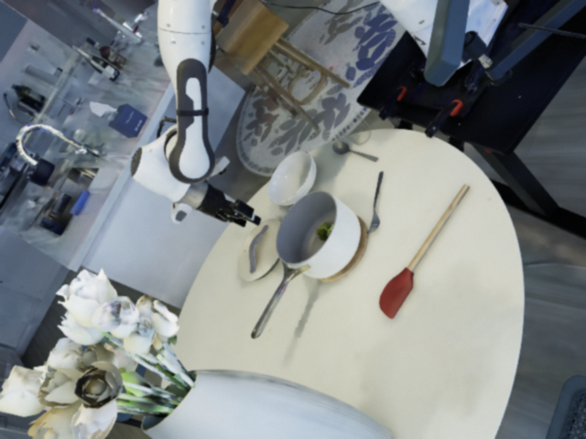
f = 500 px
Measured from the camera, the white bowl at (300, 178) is 153 centimeters away.
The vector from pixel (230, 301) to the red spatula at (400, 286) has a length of 61 centimeters.
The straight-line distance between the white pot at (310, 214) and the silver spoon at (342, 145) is 26 centimeters.
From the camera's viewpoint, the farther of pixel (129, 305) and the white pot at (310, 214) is the white pot at (310, 214).
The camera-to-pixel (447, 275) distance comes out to 101 centimeters.
